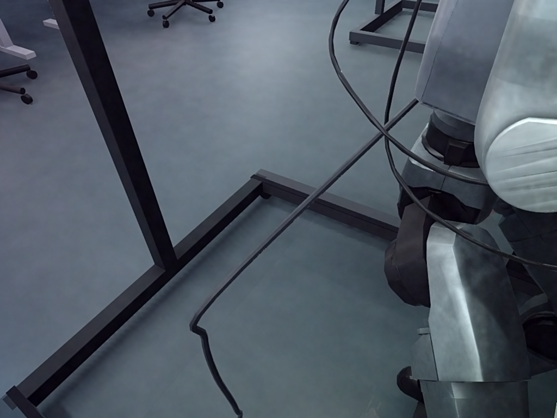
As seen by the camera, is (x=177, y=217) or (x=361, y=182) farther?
(x=361, y=182)

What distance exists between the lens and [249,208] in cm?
150.4

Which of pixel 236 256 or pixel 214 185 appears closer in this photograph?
pixel 236 256

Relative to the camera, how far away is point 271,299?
1195 millimetres

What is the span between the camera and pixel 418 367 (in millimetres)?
411

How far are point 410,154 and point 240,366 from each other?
2.831ft

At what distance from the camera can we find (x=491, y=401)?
354 millimetres

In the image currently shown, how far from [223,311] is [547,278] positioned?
839mm

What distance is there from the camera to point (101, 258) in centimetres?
135.1

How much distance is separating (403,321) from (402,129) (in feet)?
3.429

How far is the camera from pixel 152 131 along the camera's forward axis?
6.401 feet

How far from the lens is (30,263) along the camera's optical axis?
4.430 feet

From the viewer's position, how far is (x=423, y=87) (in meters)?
0.382

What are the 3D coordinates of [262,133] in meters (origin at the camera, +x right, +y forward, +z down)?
(-0.075, 1.896, -0.366)

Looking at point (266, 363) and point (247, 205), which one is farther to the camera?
point (247, 205)

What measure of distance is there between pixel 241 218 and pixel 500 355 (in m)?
1.158

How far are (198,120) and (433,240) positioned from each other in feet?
5.788

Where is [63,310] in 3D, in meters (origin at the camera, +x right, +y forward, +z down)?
(-0.656, 1.202, 0.310)

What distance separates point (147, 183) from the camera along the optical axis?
979mm

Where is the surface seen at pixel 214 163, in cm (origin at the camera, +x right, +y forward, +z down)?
(-28.4, 173.3, -20.3)

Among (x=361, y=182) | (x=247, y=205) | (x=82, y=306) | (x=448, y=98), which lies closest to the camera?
(x=448, y=98)

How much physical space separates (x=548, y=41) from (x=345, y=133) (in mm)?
1690

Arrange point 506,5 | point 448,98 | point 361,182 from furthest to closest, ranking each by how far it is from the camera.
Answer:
point 361,182
point 448,98
point 506,5
